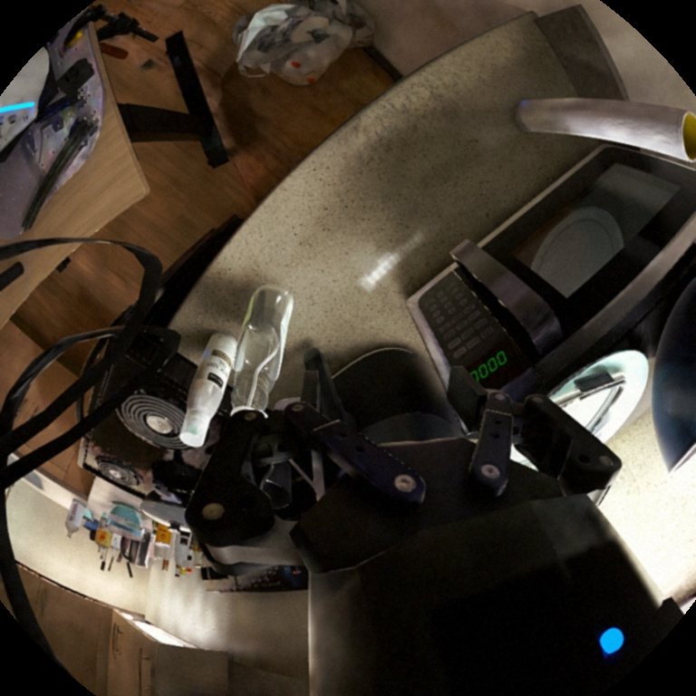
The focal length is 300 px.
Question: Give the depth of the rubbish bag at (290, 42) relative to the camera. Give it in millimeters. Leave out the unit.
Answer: 492

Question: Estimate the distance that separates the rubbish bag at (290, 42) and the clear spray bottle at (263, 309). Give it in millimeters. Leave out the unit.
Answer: 808

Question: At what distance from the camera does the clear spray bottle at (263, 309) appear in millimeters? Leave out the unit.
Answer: 366

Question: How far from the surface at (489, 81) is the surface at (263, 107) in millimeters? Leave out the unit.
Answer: 984

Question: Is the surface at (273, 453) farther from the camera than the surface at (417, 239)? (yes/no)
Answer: no

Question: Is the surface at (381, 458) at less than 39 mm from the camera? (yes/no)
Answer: no

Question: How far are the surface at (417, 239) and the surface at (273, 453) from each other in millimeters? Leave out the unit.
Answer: 394

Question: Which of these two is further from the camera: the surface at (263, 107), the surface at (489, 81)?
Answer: surface at (263, 107)

